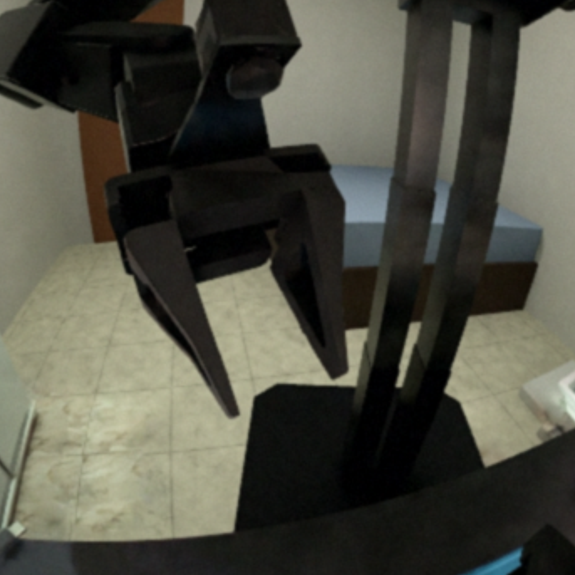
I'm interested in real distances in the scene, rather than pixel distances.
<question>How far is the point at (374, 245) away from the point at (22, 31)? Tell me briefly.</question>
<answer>Best guess: 148.3 cm.</answer>
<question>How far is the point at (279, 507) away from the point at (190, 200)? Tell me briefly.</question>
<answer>Best guess: 74.3 cm.</answer>
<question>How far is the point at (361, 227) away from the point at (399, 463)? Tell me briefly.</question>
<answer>Best guess: 103.2 cm.</answer>
